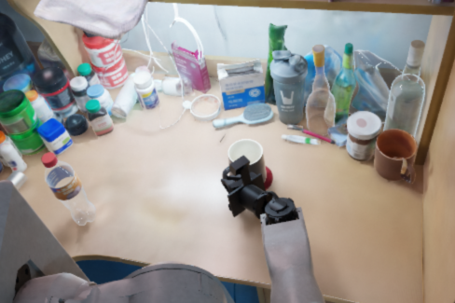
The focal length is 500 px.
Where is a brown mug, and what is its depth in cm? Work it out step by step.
Location: (396, 141)
Endpoints: (393, 180), (398, 129)
Size in the image = √((398 - 393)² + (180 - 129)²) = 51 px
Real size ≈ 12.9 cm
Distance = focal length × real size / size in the image = 500 × 12.9 / 51 = 126.5 cm
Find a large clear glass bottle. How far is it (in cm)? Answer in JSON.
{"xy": [406, 99], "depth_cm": 120.5}
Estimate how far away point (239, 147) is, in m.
1.29
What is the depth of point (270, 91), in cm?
148.6
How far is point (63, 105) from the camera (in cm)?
152.3
